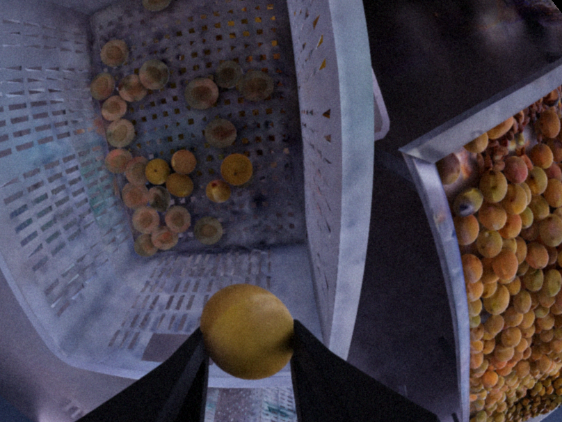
the apricot at (234, 174) gripper-relative location: left 1.8cm, then up 1.9cm, then forward 27.8cm
camera-to-ripe orange apricot at (504, 262) distance: 25.6cm
the ripe orange apricot at (504, 262) left-right offset from the fingertips: right 35.6cm
the white crate at (296, 276) side relative to gripper (left/right): right
axial distance tip to the white crate at (296, 276): 23.8cm
